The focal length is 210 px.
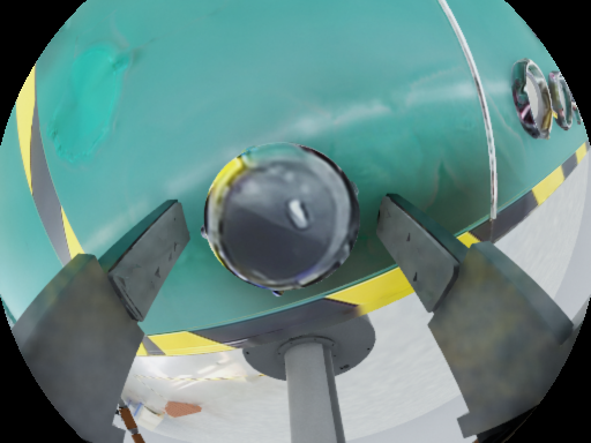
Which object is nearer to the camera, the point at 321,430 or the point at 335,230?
the point at 335,230

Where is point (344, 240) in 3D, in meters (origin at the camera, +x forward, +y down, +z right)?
(0.063, 0.006, 0.015)

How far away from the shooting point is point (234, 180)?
0.179 ft

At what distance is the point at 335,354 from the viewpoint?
0.720 m

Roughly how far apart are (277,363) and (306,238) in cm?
90.6

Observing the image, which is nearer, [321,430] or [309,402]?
[321,430]

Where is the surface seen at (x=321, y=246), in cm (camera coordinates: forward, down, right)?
(6.3, 0.8, 0.8)

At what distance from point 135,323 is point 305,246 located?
0.171 feet

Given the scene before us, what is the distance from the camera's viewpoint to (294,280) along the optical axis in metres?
0.067

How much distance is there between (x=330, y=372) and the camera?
0.585m

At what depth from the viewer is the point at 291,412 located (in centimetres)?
45.7

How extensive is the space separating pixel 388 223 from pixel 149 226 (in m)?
0.071

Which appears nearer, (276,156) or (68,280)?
(68,280)

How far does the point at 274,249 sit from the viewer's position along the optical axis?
0.206 feet

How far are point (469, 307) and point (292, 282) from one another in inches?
2.06

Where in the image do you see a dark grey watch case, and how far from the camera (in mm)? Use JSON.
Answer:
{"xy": [254, 215], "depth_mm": 59}

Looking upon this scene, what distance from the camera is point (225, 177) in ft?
0.178

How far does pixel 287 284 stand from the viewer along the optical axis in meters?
0.068
